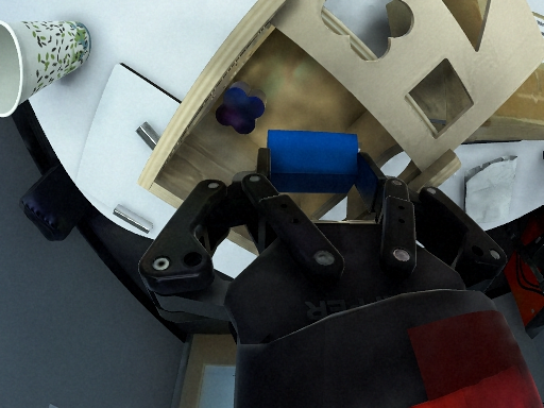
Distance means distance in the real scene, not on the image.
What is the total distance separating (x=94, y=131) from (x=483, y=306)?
14.30 inches

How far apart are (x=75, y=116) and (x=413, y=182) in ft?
1.211

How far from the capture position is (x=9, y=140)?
0.889 meters

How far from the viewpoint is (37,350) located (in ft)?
2.784

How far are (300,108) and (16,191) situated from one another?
1.557 meters

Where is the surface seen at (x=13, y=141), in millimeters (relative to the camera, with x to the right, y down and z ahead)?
(-1417, -340, 919)

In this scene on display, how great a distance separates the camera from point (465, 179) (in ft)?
0.948

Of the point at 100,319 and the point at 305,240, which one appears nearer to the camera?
the point at 305,240

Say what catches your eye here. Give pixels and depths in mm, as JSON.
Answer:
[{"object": "silver metal bar", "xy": [119, 208], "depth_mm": 327}, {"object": "long blue block", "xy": [294, 173], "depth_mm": 156}, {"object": "dark blue clover block", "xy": [240, 105], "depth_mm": 219}, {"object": "white folded cloth", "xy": [493, 205], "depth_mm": 297}]

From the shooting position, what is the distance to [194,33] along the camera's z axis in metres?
0.210

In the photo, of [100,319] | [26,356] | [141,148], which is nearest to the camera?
[141,148]

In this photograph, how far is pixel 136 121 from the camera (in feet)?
0.851

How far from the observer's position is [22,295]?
871 millimetres

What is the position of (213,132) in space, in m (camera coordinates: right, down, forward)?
(-0.053, -0.065, 0.229)

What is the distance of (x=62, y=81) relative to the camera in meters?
0.229

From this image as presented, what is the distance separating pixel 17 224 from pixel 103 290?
76.8cm

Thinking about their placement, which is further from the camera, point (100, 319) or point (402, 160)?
point (100, 319)

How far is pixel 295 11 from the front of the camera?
9.8cm
